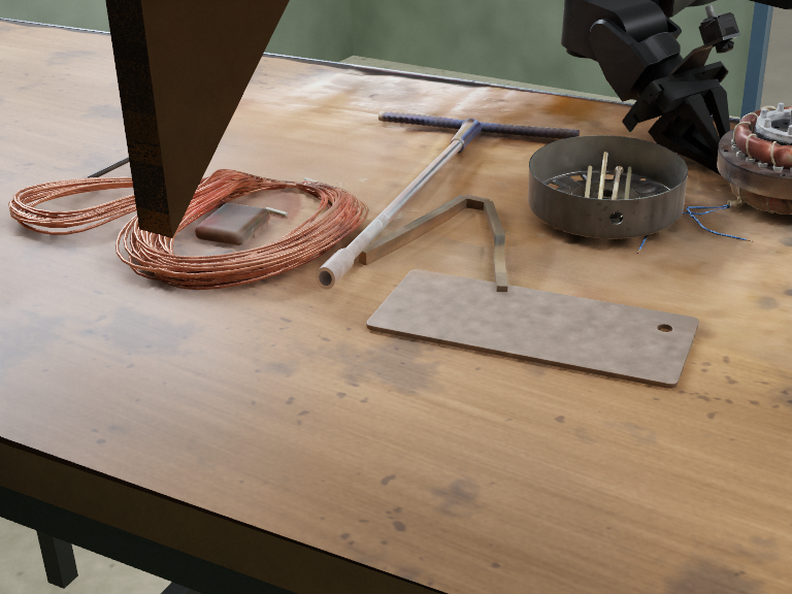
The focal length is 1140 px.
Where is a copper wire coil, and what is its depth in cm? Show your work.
Position in the image: (228, 179)
Edges: (124, 262), (344, 189)
Span in pixels = sqrt((344 - 124)^2 + (262 - 189)^2) = 232 px
Real span: about 20.7 cm
Depth = focal length * real span / span in pixels = 1140 * 20.7 / 232 = 101.7 cm
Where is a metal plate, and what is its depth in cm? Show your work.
Position in the image: (604, 340)
Edges: (388, 296), (688, 354)
Span in pixels = sqrt((688 - 388)^2 + (354 - 296)^2) = 306 px
Real span: about 23.4 cm
Depth = focal length * real span / span in pixels = 1140 * 23.4 / 306 = 87.2 cm
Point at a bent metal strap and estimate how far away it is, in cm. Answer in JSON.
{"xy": [375, 248], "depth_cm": 95.8}
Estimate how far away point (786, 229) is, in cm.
100.3
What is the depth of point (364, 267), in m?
0.953
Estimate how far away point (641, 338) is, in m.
0.835
